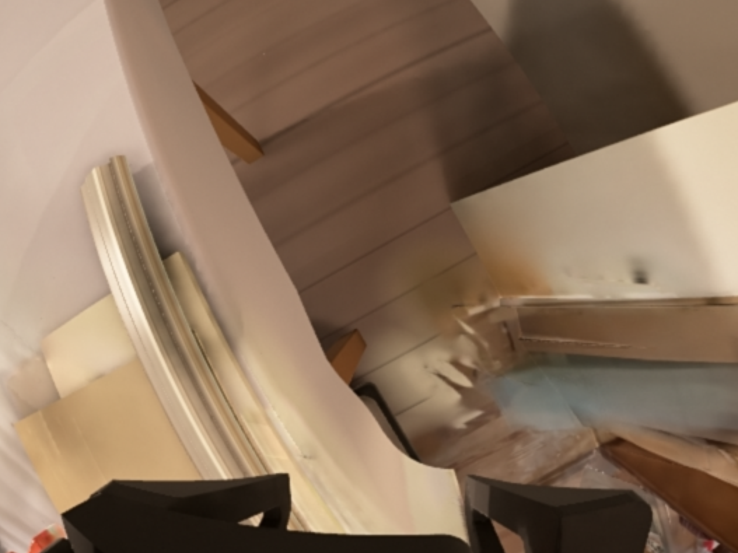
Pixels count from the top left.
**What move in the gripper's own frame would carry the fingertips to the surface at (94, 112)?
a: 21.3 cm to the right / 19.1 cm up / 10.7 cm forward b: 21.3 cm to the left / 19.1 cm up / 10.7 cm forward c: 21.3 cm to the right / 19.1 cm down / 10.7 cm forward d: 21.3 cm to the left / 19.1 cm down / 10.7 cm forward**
b

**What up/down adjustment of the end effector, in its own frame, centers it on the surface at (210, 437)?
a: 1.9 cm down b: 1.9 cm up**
a

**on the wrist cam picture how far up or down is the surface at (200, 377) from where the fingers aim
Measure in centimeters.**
1.7 cm up

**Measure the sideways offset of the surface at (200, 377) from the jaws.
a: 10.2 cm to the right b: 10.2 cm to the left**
b

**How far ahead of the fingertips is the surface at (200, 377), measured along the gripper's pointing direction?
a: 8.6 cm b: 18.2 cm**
a

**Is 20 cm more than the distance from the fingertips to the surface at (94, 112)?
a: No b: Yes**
a

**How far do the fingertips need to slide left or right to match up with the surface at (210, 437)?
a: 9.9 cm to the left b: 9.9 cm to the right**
a

